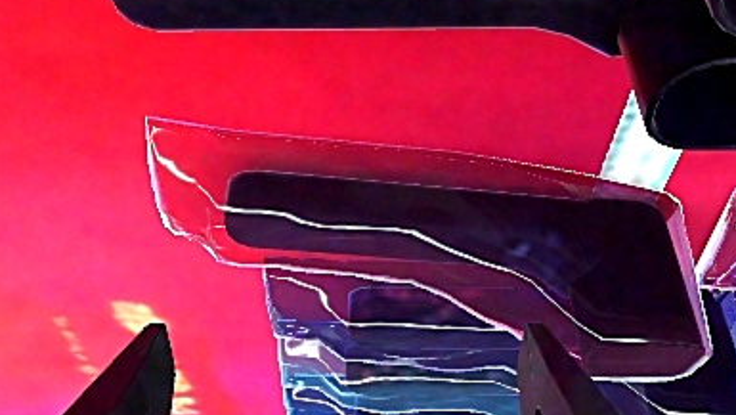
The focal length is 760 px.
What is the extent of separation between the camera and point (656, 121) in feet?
0.460

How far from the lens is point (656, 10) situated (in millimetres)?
136

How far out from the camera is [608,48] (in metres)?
0.152

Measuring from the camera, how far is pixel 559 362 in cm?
12.3

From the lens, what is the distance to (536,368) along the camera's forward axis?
0.424 feet
